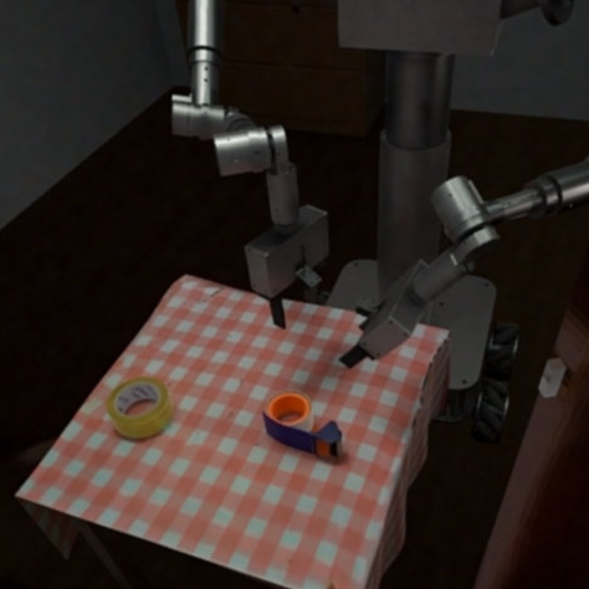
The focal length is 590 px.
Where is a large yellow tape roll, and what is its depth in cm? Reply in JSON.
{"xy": [138, 390], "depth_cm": 108.9}
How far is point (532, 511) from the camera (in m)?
0.664
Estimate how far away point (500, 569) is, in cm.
77.1
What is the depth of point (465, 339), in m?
1.654
